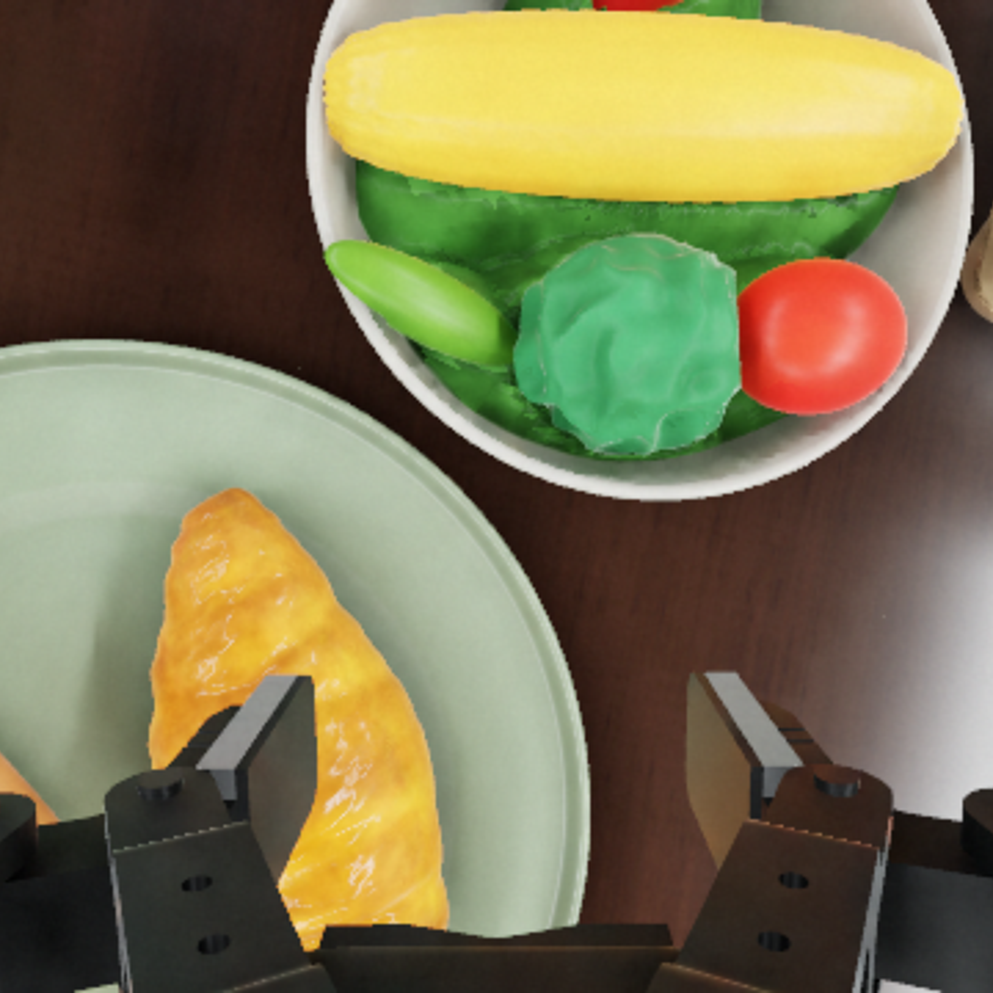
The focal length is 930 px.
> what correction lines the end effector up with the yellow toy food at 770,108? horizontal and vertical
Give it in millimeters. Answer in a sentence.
Aligning the claw with the yellow toy food in the gripper's own frame takes 62 mm right and 116 mm up.
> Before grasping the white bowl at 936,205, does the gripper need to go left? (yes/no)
No
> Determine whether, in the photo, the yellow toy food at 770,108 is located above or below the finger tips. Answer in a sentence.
The yellow toy food at 770,108 appears above the finger tips in the photo.
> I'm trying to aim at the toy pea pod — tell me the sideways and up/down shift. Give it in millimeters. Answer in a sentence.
Relative to where the gripper currently aims, the toy pea pod lies 17 mm left and 67 mm up.
